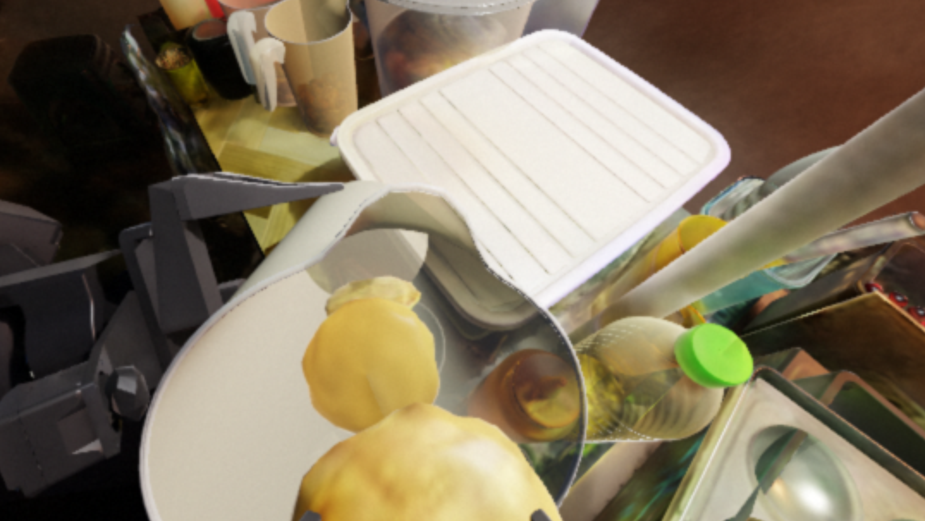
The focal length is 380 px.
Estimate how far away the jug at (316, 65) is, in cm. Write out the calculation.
True size ≈ 13.2 cm
Edge pixels: (251, 70), (354, 63)
Size in the image = √((354 - 251)² + (70 - 63)²) = 103 px
Depth = focal length × true size / size in the image = 380 × 13.2 / 103 = 48.7 cm
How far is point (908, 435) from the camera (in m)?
0.270
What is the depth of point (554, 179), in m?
0.394
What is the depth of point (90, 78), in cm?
142.1
